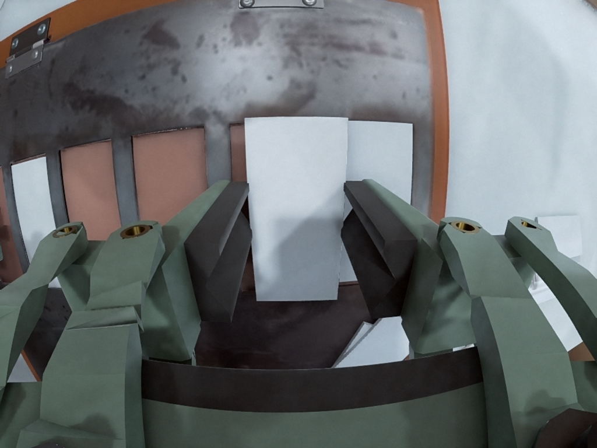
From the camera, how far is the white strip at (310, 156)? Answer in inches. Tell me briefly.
Looks like 3.7 inches.

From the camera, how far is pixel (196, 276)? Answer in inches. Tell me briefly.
Looks like 2.2 inches.

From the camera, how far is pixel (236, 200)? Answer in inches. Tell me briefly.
Looks like 3.1 inches.

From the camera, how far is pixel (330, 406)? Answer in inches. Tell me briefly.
Looks like 0.8 inches.

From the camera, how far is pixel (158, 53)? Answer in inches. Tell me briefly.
Looks like 3.7 inches.

